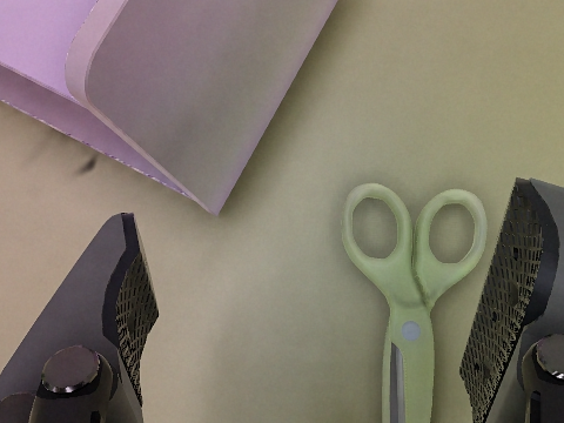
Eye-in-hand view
[INFO] depth excess of the surface at (210,26) over the surface at (118,62) (mm): 32
[INFO] measured depth of the green scissors at pixel (405,341) (mm): 227
[INFO] true distance the surface at (210,26) to the green scissors at pixel (405,341) (mm): 146
[INFO] distance the surface at (61,361) to the surface at (118,62) (mm): 63
[INFO] the surface at (61,361) camera distance (mm): 84
[INFO] the surface at (106,364) z-depth (mm): 86
